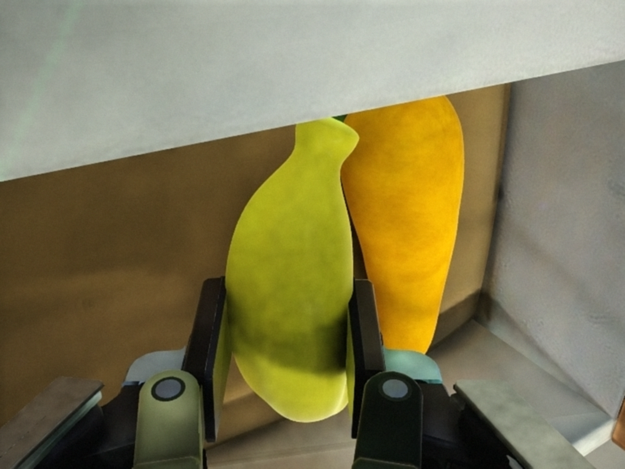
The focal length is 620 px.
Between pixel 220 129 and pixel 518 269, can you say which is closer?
pixel 220 129

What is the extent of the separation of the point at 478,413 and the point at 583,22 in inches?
2.89

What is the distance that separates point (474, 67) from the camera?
0.10 metres

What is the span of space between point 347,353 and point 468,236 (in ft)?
0.39

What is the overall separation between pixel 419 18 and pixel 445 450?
8.0 centimetres

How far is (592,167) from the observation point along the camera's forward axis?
0.22 meters

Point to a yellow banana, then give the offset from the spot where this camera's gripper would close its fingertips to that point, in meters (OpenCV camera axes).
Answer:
[304, 370], offset (0.005, 0.013, -0.017)

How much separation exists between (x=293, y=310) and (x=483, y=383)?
1.81 inches

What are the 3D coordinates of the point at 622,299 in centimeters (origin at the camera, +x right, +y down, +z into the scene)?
(11.0, 2.3, 22.1)

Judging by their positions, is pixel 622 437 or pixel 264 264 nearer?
pixel 264 264

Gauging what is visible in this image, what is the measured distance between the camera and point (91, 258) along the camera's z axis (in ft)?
0.57

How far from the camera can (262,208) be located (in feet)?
0.49

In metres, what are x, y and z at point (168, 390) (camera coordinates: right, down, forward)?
(-0.029, 0.031, 0.124)

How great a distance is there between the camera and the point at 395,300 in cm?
21.3

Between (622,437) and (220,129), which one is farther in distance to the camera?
(622,437)

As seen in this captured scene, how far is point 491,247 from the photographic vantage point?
0.27m

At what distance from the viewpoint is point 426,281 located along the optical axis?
20.7 centimetres

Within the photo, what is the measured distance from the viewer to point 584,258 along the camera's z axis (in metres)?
0.23
